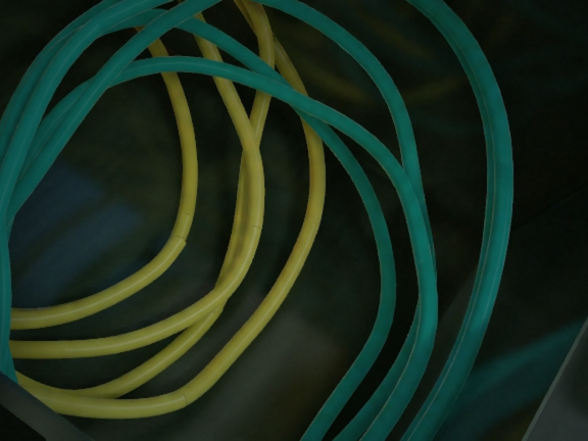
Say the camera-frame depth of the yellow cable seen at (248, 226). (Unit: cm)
16.0

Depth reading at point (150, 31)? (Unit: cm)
14.8

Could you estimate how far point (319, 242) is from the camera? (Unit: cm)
17.2

